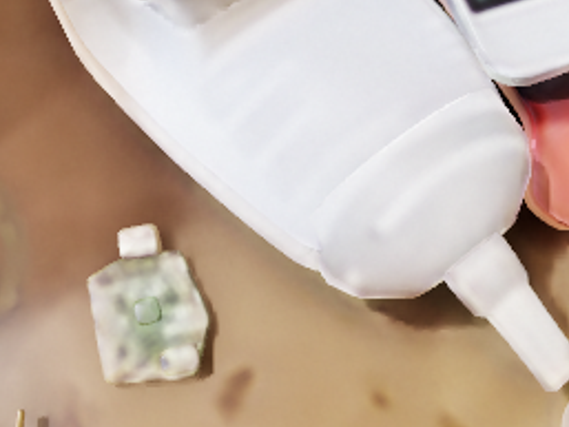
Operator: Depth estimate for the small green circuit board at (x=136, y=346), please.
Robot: 119 mm
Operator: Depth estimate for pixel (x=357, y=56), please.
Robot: 111 mm
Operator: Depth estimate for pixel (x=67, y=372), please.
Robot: 120 mm
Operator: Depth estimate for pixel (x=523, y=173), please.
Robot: 104 mm
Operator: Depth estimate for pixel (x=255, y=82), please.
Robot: 109 mm
